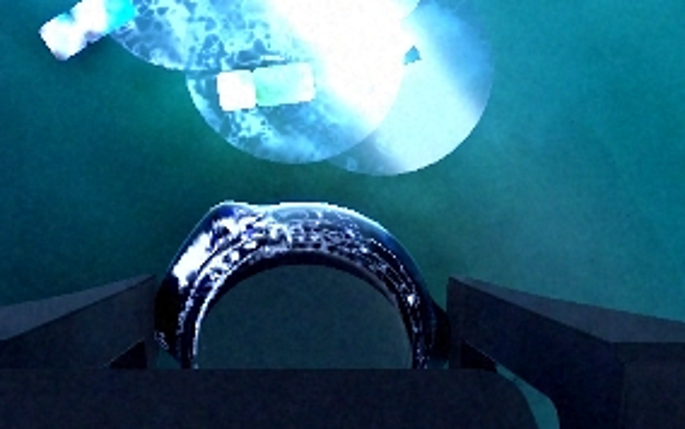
<question>What depth would a depth sensor at the camera report for the spot at <88, 374> (millimetres)?</question>
<answer>82 mm</answer>
<question>I want to know how far the spot at <66, 95> is from the camera. I need it in millimetres.</question>
<answer>175 mm</answer>
<question>The spot at <681, 410> is how far from the camera (millimetres)?</question>
<answer>89 mm</answer>
<question>Which object lies further away from the lens, the spot at <652, 51> or the spot at <637, 425>?</question>
<answer>The spot at <652, 51></answer>
<question>What's the camera's distance to the spot at <124, 107> (millimetres)?</question>
<answer>176 mm</answer>
<question>Distance of the spot at <681, 410> relative to the spot at <637, 425> (millimetres)?</question>
<answer>4 mm</answer>
